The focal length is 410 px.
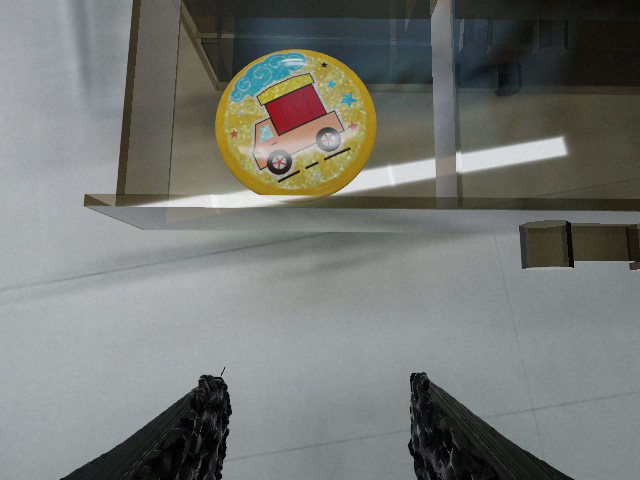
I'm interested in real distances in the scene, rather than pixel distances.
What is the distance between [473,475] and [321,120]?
0.269 ft

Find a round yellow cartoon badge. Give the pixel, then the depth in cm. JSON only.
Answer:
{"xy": [305, 104], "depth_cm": 10.4}

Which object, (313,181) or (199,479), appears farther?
(313,181)

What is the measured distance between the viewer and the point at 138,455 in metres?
0.062

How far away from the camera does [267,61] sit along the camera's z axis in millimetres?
108

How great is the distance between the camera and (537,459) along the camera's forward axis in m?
0.061

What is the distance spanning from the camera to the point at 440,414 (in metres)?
0.080

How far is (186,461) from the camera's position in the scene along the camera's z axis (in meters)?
0.075

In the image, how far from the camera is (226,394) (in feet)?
0.325

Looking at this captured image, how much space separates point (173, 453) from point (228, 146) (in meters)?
0.070

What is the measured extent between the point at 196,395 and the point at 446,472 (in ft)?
0.161

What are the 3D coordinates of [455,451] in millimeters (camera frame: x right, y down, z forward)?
(23, 36, 70)

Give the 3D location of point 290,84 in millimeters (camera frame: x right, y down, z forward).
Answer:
(-8, -40, 105)

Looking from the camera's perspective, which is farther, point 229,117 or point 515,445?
point 229,117

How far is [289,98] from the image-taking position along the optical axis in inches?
4.12

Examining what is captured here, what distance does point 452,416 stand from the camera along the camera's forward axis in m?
0.076
